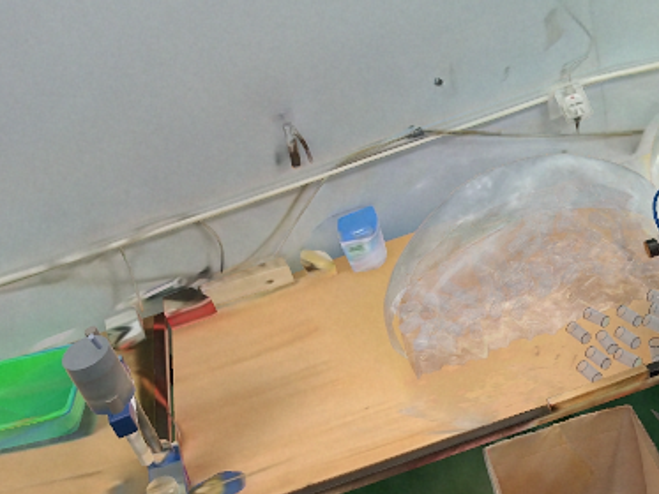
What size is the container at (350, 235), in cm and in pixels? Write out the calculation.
Actual size ≈ 15.5 cm
Edge pixels: (352, 213), (371, 269)
Size in pixels = √((371 - 352)² + (269 - 213)²) = 59 px
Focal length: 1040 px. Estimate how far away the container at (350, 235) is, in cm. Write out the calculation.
Depth = focal length · actual size / size in pixels = 1040 · 15.5 / 59 = 273.2 cm
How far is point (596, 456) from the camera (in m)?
2.297
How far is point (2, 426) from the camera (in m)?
2.425
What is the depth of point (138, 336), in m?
2.689
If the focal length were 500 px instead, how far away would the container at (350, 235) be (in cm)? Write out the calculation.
Depth = focal length · actual size / size in pixels = 500 · 15.5 / 59 = 131.4 cm
